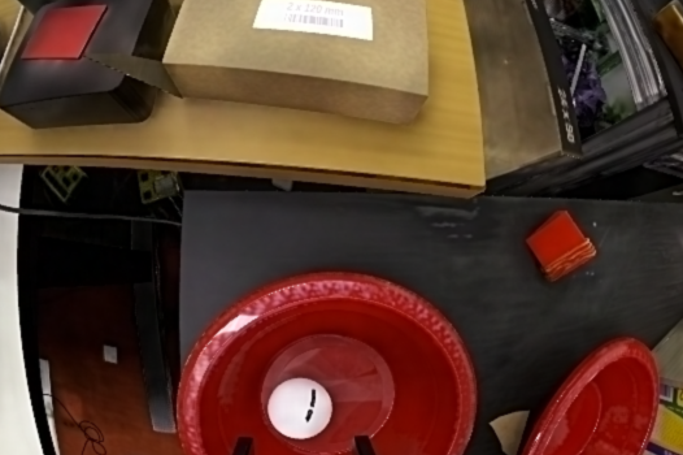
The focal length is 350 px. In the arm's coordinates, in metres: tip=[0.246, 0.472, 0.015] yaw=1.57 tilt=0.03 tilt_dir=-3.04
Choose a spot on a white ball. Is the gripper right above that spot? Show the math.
White ball: pixel (310, 403)
Going straight down, the gripper lands at: (303, 421)
Error right in the image ≈ 0.004 m
Error up in the image ≈ 0.010 m
Image right, in the arm's axes = (cos(yaw), sin(yaw)) = (cos(1.57), sin(1.57)) = (0.001, 1.000)
Image up, in the arm's axes = (-sin(yaw), cos(yaw)) = (-1.000, 0.001)
Move = error right · image right + error up · image up = 0.004 · (0.001, 1.000) + 0.010 · (-1.000, 0.001) = (-0.010, 0.004) m
Goal = tip + move = (0.246, 0.472) + (-0.010, 0.004) = (0.236, 0.476) m
Length of the move = √((-0.010)² + 0.004²) = 0.011 m
Lined up (within 0.02 m)? 0.011 < 0.02, so yes
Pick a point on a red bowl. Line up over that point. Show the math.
Red bowl: pixel (597, 429)
Going straight down, the gripper lands at: (303, 421)
Error right in the image ≈ 0.282 m
Error up in the image ≈ -0.085 m
Image right, in the arm's axes = (cos(yaw), sin(yaw)) = (cos(1.57), sin(1.57)) = (0.001, 1.000)
Image up, in the arm's axes = (-sin(yaw), cos(yaw)) = (-1.000, 0.001)
Move = error right · image right + error up · image up = 0.282 · (0.001, 1.000) + (-0.085) · (-1.000, 0.001) = (0.085, 0.282) m
Goal = tip + move = (0.246, 0.472) + (0.085, 0.282) = (0.331, 0.754) m
Length of the move = √(0.085² + 0.282²) = 0.295 m
Lined up already (within 0.02 m)? 0.295 ≥ 0.02, so no
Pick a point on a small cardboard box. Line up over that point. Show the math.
Small cardboard box: pixel (326, 37)
Going straight down, the gripper lands at: (303, 421)
Error right in the image ≈ 0.013 m
Error up in the image ≈ 0.218 m
Image right, in the arm's axes = (cos(yaw), sin(yaw)) = (cos(1.57), sin(1.57)) = (0.001, 1.000)
Image up, in the arm's axes = (-sin(yaw), cos(yaw)) = (-1.000, 0.001)
Move = error right · image right + error up · image up = 0.013 · (0.001, 1.000) + 0.218 · (-1.000, 0.001) = (-0.218, 0.013) m
Goal = tip + move = (0.246, 0.472) + (-0.218, 0.013) = (0.028, 0.485) m
Length of the move = √((-0.218)² + 0.013²) = 0.218 m
Lined up already (within 0.02 m)? 0.218 ≥ 0.02, so no
